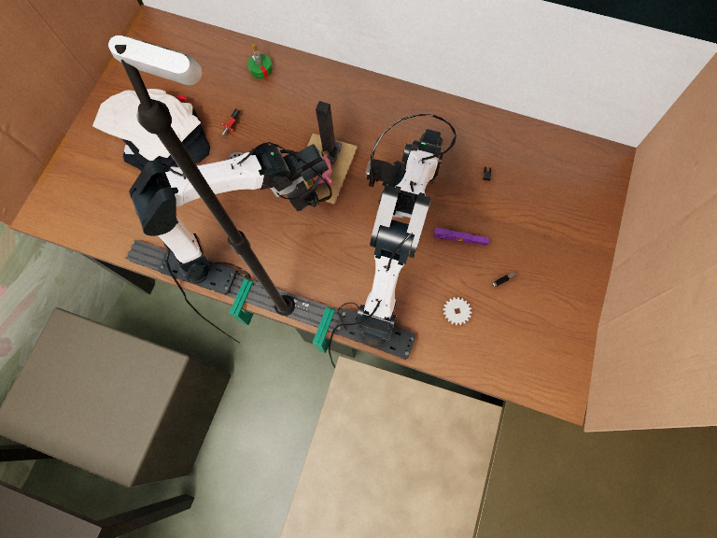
Check: the spot at pixel (x=60, y=216) nearer than 70 cm to camera?
No
Between the spot at pixel (x=60, y=216) and the black post seen at (x=329, y=136), how far is it, in cm? Tell me briefly.
Roughly 80 cm.
Between the green cylinder seen at (x=255, y=64) and the gear seen at (x=465, y=316), which is further from where the shot was taken? Answer in a sentence.
The green cylinder is further away.
Depth of the black post seen at (x=329, y=136) from the viewer, in cm? Tell me briefly.
137 cm from the camera.
From where this photo was taken, how far away is the spot at pixel (x=29, y=53), in cm? Answer in a sentence.
The spot at pixel (x=29, y=53) sits about 134 cm away.
